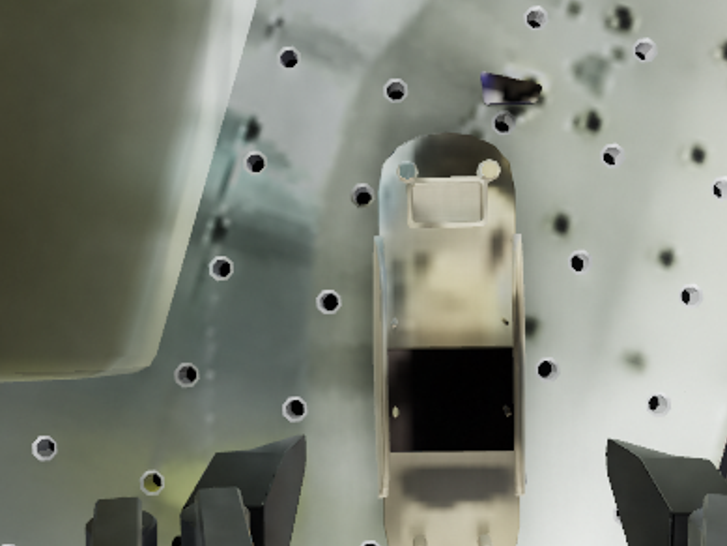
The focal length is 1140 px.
From where the picture was taken, the spot at (541, 526) is about 24.9 centimeters away.
Comparing how far the spot at (176, 515) and the spot at (176, 543) are from the camera, the farther is the spot at (176, 515).
The distance from the camera to the spot at (397, 382) is 23.3 centimeters.
Out of the spot at (64, 159) and the spot at (481, 55), the one further from the camera is the spot at (481, 55).
The camera is separated from the spot at (645, 206) by 25.1 centimeters.
